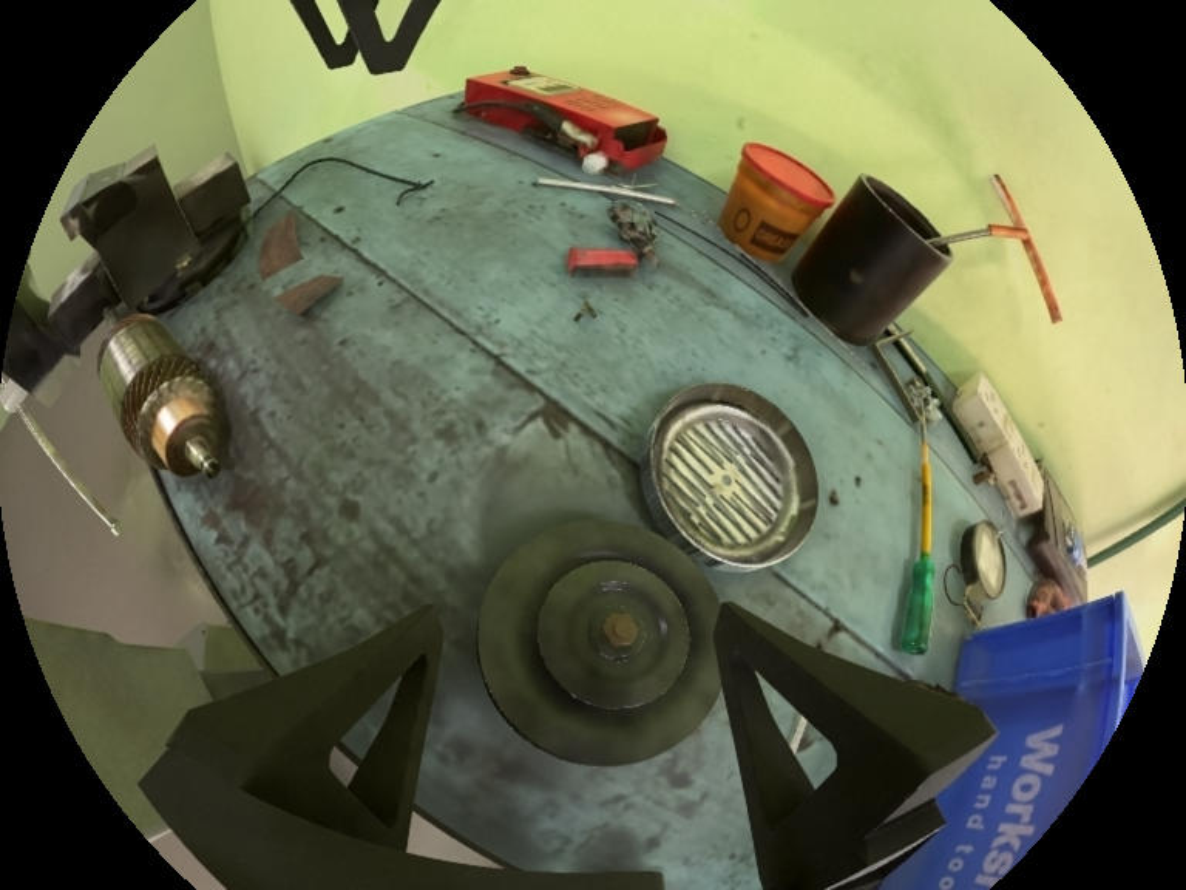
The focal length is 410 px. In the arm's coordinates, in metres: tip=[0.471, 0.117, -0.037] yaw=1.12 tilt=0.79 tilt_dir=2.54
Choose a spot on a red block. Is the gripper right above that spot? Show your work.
Red block: at (626, 261)
Going straight down, the gripper lands at: (556, 626)
Gap right in the picture: about 0.047 m
Gap up in the picture: about 0.256 m
Picture right, in the arm's axes = (cos(yaw), sin(yaw)) = (cos(1.12), sin(1.12)) = (0.436, 0.900)
Picture up, in the arm's axes = (-sin(yaw), cos(yaw)) = (-0.900, 0.436)
Move = gap right * picture right + gap up * picture up = 0.047 * (0.436, 0.900) + 0.256 * (-0.900, 0.436) = (-0.210, 0.154) m
Goal = tip + move = (0.471, 0.117) + (-0.210, 0.154) = (0.261, 0.271) m
Length of the move = sqrt((-0.210)^2 + 0.154^2) = 0.260 m
Lined up (within 0.02 m)? 0.260 >= 0.02, so no
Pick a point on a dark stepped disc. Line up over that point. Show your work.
Dark stepped disc: at (606, 634)
Going straight down, the gripper lands at: (556, 626)
Gap right in the picture: about 0.018 m
Gap up in the picture: about -0.003 m
Picture right, in the arm's axes = (cos(yaw), sin(yaw)) = (cos(1.12), sin(1.12)) = (0.436, 0.900)
Picture up, in the arm's axes = (-sin(yaw), cos(yaw)) = (-0.900, 0.436)
Move = gap right * picture right + gap up * picture up = 0.018 * (0.436, 0.900) + (-0.003) * (-0.900, 0.436) = (0.011, 0.015) m
Goal = tip + move = (0.471, 0.117) + (0.011, 0.015) = (0.482, 0.132) m
Length of the move = sqrt(0.011^2 + 0.015^2) = 0.019 m
Lined up already (within 0.02 m)? 0.019 < 0.02, so yes
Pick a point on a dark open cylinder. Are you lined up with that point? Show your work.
Dark open cylinder: at (859, 289)
Going straight down, the gripper lands at: (556, 626)
Gap right in the picture: about 0.256 m
Gap up in the picture: about 0.253 m
Picture right, in the arm's axes = (cos(yaw), sin(yaw)) = (cos(1.12), sin(1.12)) = (0.436, 0.900)
Picture up, in the arm's axes = (-sin(yaw), cos(yaw)) = (-0.900, 0.436)
Move = gap right * picture right + gap up * picture up = 0.256 * (0.436, 0.900) + 0.253 * (-0.900, 0.436) = (-0.116, 0.341) m
Goal = tip + move = (0.471, 0.117) + (-0.116, 0.341) = (0.355, 0.458) m
Length of the move = sqrt((-0.116)^2 + 0.341^2) = 0.360 m
Lined up (within 0.02 m)? 0.360 >= 0.02, so no
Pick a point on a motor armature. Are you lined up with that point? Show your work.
Motor armature: at (135, 359)
Going straight down, the gripper lands at: (556, 626)
Gap right in the picture: about -0.265 m
Gap up in the picture: about 0.100 m
Picture right, in the arm's axes = (cos(yaw), sin(yaw)) = (cos(1.12), sin(1.12)) = (0.436, 0.900)
Picture up, in the arm's axes = (-sin(yaw), cos(yaw)) = (-0.900, 0.436)
Move = gap right * picture right + gap up * picture up = -0.265 * (0.436, 0.900) + 0.100 * (-0.900, 0.436) = (-0.206, -0.195) m
Goal = tip + move = (0.471, 0.117) + (-0.206, -0.195) = (0.265, -0.078) m
Length of the move = sqrt((-0.206)^2 + (-0.195)^2) = 0.284 m
Lined up (within 0.02 m)? 0.284 >= 0.02, so no
